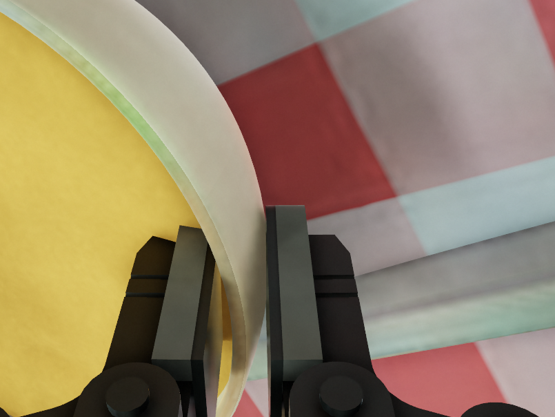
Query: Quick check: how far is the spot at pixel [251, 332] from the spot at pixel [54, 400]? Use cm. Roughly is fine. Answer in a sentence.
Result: Measured point to point, the spot at pixel [251, 332] and the spot at pixel [54, 400] are 7 cm apart.
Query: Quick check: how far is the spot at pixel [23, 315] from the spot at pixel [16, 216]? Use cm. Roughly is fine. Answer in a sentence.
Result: Measured point to point, the spot at pixel [23, 315] and the spot at pixel [16, 216] are 3 cm apart.
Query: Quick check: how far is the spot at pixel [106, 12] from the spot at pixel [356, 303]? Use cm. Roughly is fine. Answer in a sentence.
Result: Measured point to point, the spot at pixel [106, 12] and the spot at pixel [356, 303] are 6 cm apart.
